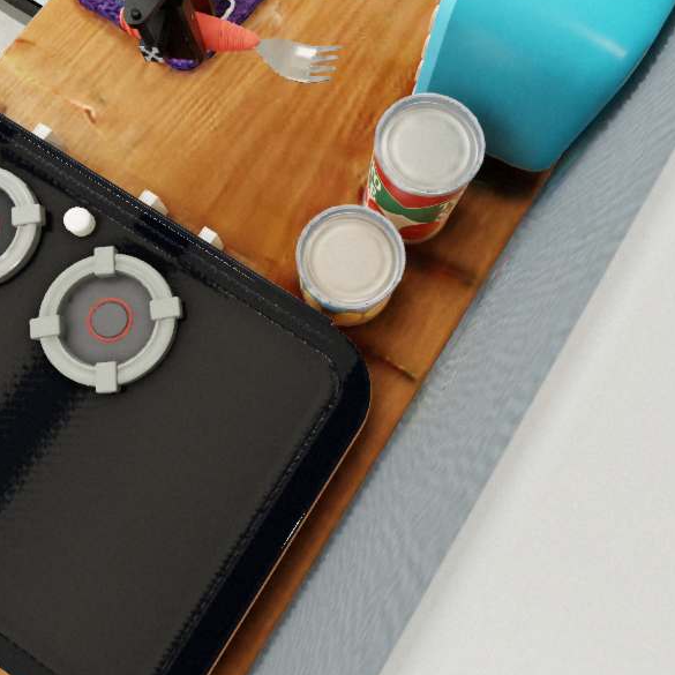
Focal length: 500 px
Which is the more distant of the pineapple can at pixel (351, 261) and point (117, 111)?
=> point (117, 111)
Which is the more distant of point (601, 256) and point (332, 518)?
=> point (332, 518)
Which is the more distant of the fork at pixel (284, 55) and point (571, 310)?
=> the fork at pixel (284, 55)
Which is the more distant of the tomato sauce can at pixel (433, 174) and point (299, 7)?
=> point (299, 7)
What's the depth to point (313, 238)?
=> 0.322 m
